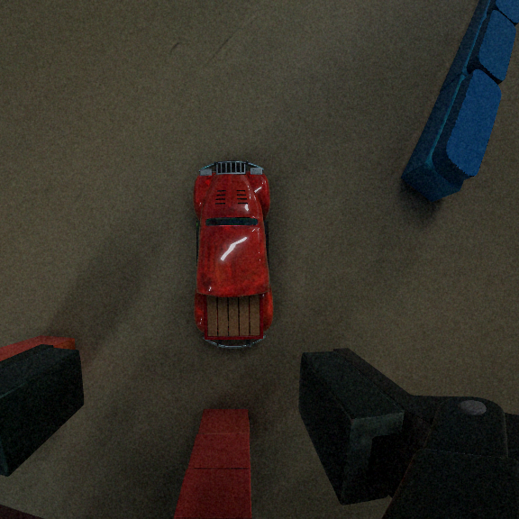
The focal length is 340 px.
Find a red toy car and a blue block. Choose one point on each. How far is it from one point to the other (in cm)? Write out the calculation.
Red toy car: at (224, 261), depth: about 18.4 cm
Blue block: at (459, 117), depth: about 17.2 cm
Offset in the image plane: about 17.7 cm
Depth offset = 18.4 - 17.2 = 1.2 cm
Total distance = sqrt(offset in the image plane^2 + depth offset^2) = sqrt(17.7^2 + 1.2^2) = 17.7 cm
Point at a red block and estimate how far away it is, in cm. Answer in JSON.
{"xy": [229, 421], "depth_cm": 20.1}
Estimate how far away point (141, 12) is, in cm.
23.8
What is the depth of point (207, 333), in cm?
20.0
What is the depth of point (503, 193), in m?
0.226
